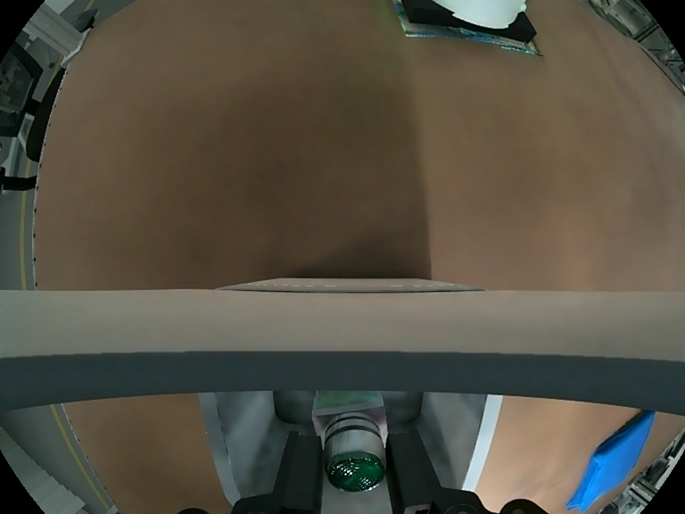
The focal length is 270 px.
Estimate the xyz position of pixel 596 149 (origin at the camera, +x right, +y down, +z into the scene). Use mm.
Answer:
(326, -138, 219)

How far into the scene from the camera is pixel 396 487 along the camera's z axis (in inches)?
2.92

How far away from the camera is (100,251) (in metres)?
0.223

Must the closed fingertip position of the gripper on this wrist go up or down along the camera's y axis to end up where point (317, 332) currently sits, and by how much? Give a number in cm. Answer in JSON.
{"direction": "up", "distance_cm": 8.7}

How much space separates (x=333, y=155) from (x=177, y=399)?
11.40 inches

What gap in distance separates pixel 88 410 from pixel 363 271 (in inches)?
17.43

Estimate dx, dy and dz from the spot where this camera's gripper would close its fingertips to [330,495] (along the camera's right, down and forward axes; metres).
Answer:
(-0.013, 0.064, 0.019)

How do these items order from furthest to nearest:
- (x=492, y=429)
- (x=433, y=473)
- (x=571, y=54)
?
(x=571, y=54) > (x=492, y=429) > (x=433, y=473)

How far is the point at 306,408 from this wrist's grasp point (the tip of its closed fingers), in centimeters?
12.2

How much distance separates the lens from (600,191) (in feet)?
0.718

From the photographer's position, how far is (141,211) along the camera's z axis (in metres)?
0.222

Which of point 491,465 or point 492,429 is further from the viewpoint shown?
point 491,465

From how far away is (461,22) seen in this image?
20.8 cm

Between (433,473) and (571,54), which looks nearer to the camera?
(433,473)

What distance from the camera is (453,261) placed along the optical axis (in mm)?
220

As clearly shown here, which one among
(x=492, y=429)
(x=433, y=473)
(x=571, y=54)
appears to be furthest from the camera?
(x=571, y=54)

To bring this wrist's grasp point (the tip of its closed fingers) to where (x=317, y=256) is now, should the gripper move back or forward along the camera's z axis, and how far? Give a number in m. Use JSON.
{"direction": "forward", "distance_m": 0.110}

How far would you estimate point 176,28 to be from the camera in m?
0.223

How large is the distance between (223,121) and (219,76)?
0.206 feet

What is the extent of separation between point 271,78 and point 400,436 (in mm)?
301

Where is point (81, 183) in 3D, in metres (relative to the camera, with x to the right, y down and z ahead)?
(-0.335, -0.095, 0.223)

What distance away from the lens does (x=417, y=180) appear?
221 millimetres

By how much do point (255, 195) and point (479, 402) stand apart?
0.736 ft

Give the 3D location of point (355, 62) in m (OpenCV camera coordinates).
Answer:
(0.013, -0.194, 0.221)

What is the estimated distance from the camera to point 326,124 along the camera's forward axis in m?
0.221

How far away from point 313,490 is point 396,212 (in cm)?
20.0

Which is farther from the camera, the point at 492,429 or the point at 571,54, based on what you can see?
the point at 571,54
